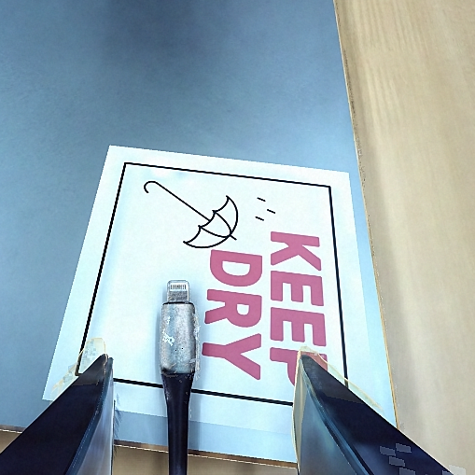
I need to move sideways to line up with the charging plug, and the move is 0.4 centimeters to the left.
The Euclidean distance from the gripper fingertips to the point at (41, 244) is 8.4 centimeters.
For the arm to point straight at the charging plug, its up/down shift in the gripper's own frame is 2.9 centimeters down.
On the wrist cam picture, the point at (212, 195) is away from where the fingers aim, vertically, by 0.9 centimeters up.
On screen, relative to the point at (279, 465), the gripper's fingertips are higher.
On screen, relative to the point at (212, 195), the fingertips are lower.
